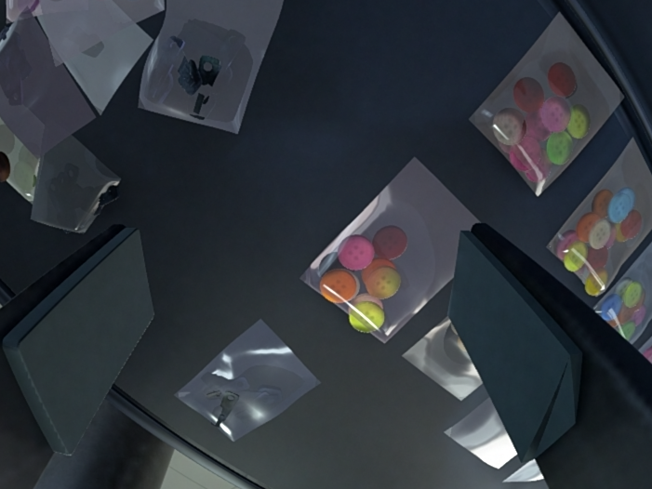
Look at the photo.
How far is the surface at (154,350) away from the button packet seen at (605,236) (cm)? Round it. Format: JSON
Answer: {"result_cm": 23}
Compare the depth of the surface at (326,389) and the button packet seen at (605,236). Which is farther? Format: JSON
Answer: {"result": "surface at (326,389)"}
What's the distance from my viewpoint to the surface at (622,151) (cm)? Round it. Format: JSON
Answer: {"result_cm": 16}
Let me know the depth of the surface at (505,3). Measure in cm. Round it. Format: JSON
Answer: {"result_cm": 14}
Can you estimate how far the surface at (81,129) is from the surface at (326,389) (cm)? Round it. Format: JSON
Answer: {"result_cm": 17}
